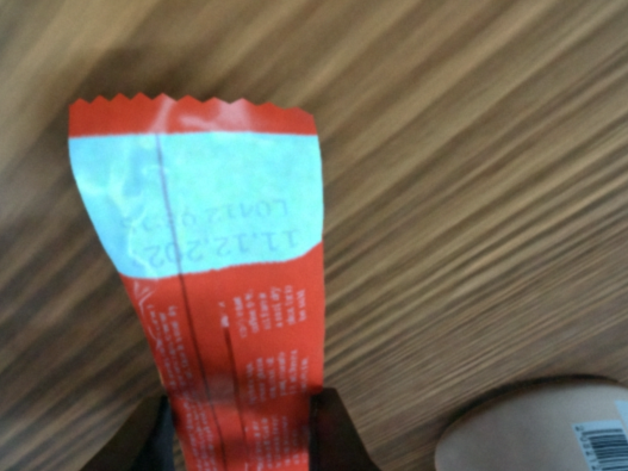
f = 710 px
1. I need to know which of the spot at pixel [35, 454] and the spot at pixel [130, 422] is farther from the camera.
The spot at pixel [35, 454], it's more distant.
2. I need to know which of the spot at pixel [538, 327] and the spot at pixel [404, 181] is farther from the camera.
The spot at pixel [538, 327], it's more distant.
3. I need to know which of the spot at pixel [346, 180] and the spot at pixel [405, 450] is farther from the camera.
The spot at pixel [405, 450], it's more distant.
4. Could you estimate how far the spot at pixel [82, 192] is from the camera?
The spot at pixel [82, 192] sits about 0.093 metres away.
